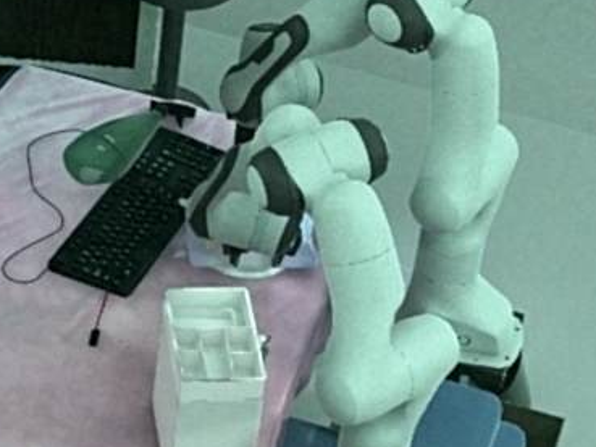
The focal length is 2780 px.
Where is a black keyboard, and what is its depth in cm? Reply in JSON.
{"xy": [121, 228], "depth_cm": 488.1}
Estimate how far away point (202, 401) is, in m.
4.317
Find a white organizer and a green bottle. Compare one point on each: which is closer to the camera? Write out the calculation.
White organizer: pixel (194, 371), depth ~ 435.8 cm
Green bottle: pixel (117, 137), depth ~ 497.3 cm
Compare the depths: 435.8 < 497.3
Closer to the camera: white organizer
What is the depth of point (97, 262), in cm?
480.5
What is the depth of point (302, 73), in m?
4.716
